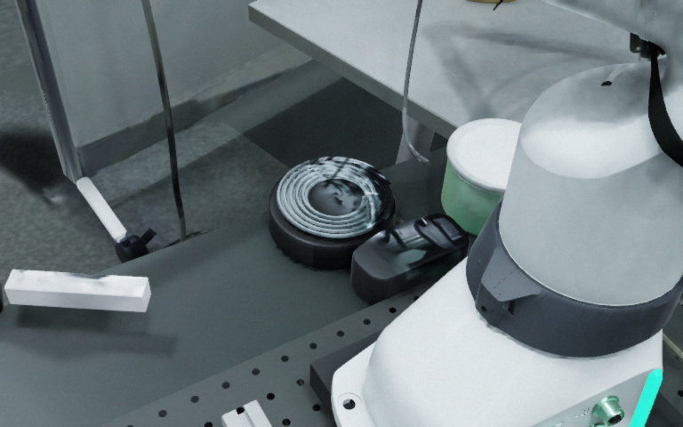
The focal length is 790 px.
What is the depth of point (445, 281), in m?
0.511
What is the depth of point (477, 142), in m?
0.746
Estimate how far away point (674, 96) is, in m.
0.342
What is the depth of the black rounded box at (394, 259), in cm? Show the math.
Real size: about 11.1 cm
Edges: (350, 279), (464, 229)
Size in the image = sqrt((464 - 350)^2 + (279 - 229)^2) = 124 px
Distance = focal length * real size / size in the image = 790 * 11.1 / 124 = 70.7 cm
